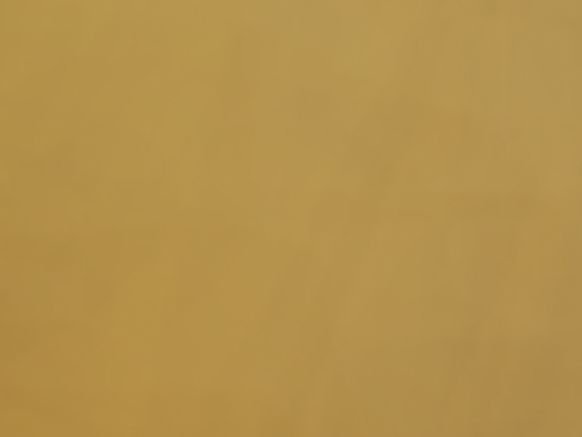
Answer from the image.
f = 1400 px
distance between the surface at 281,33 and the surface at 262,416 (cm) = 3.7
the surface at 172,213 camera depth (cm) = 11.8
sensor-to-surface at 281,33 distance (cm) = 12.7
